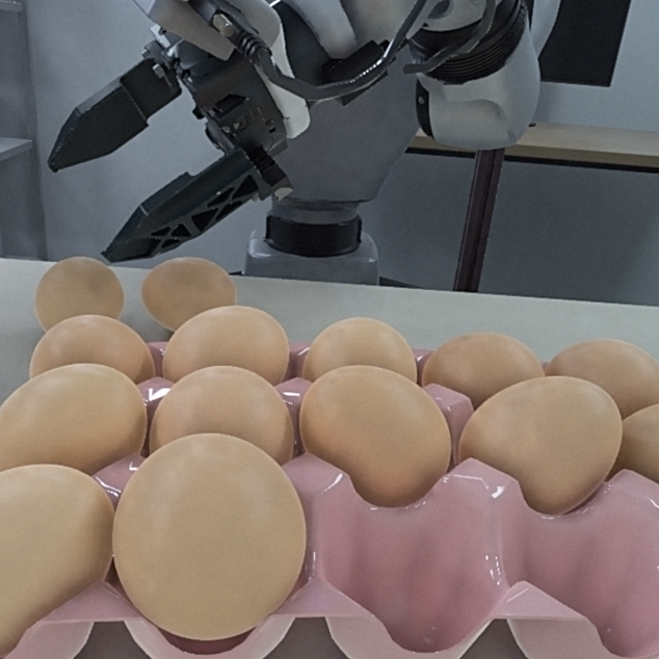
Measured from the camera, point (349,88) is 10.3 in away.
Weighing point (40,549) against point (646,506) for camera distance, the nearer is point (40,549).
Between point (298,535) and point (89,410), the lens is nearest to point (298,535).
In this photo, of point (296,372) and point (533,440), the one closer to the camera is point (533,440).
